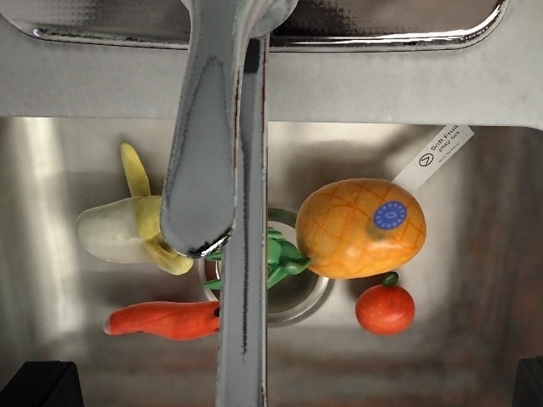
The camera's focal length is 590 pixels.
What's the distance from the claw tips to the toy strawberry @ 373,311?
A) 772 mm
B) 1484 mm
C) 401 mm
C
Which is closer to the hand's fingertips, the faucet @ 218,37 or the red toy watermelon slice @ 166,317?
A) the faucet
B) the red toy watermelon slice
A
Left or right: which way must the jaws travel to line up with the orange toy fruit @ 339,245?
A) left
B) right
B
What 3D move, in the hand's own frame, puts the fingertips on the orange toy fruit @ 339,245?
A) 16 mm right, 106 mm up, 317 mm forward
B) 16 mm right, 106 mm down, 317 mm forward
B
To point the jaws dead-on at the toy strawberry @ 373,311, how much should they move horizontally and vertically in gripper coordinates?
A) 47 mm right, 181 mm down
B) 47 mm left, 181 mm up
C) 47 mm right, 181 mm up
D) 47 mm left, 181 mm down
A
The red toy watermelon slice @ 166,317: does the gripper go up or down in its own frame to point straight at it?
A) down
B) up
A
